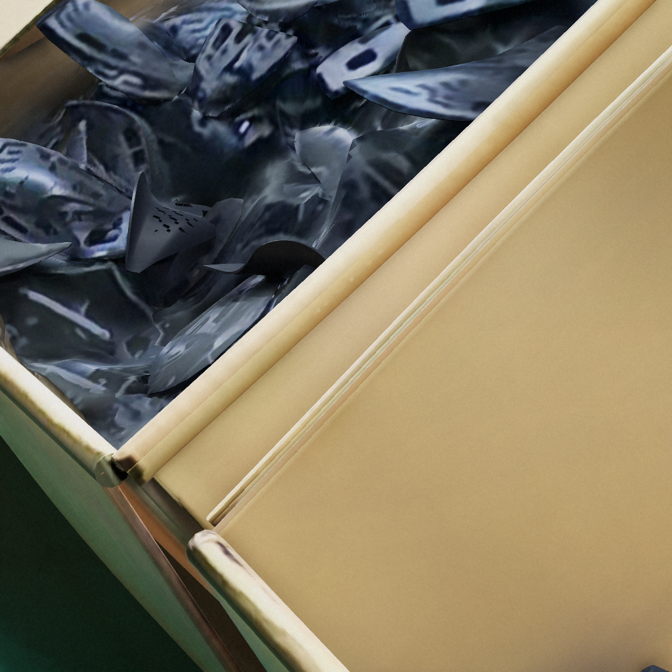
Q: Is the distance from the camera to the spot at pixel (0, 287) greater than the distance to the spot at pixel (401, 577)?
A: Yep.
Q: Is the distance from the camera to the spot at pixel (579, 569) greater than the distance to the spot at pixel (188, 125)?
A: Nope.
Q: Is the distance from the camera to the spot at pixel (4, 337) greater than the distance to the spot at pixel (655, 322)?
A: Yep.
